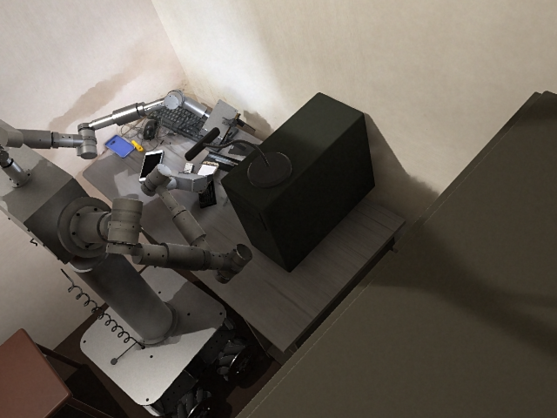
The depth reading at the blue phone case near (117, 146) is 2.3 metres.
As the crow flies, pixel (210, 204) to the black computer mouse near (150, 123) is 0.5 metres.
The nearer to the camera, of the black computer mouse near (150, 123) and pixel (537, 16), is pixel (537, 16).
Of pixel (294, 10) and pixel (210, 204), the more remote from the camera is pixel (210, 204).
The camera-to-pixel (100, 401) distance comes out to 2.4 metres.
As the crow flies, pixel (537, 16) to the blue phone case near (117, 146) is 1.7 metres.
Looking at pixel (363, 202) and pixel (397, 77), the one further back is pixel (363, 202).
